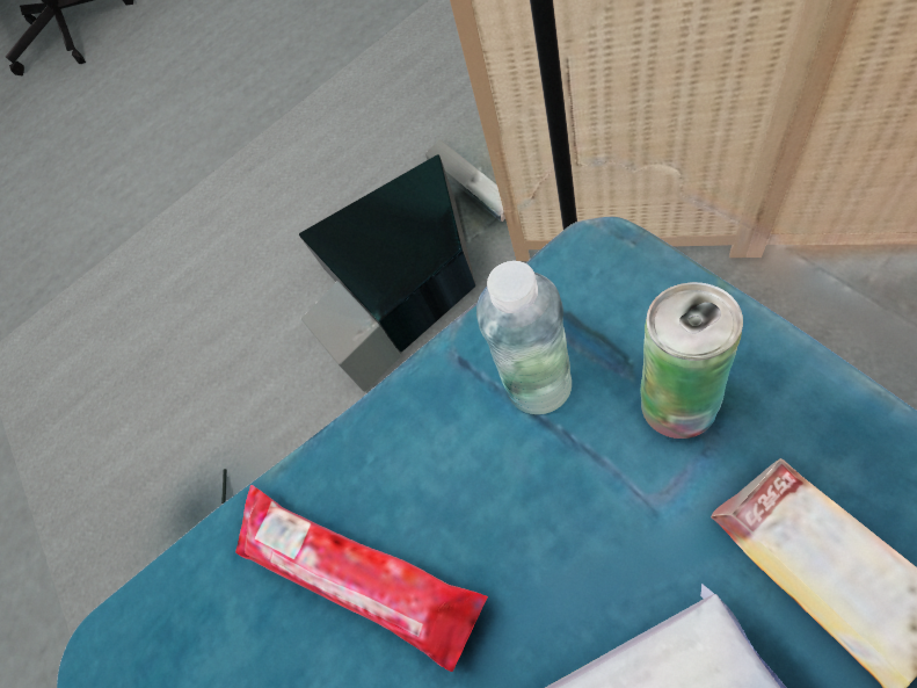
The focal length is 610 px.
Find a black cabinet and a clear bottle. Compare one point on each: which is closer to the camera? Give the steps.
Black cabinet: at (405, 255), depth: about 143.4 cm
Clear bottle: at (515, 341), depth: about 40.8 cm
Depths: 40.8 < 143.4
Closer: clear bottle
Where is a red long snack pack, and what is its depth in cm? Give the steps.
Location: (336, 564)
Edges: (242, 526), (470, 634)
Apparent span = sqrt((470 - 242)^2 + (634 - 526)^2) = 252 px
True span: about 20.9 cm
Distance from the camera = focal length * true span / apparent span = 610 * 20.9 / 252 = 50.6 cm
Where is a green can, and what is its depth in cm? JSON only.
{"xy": [689, 328], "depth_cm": 37.5}
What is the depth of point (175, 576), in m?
0.575
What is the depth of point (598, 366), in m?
0.535
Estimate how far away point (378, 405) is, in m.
0.586
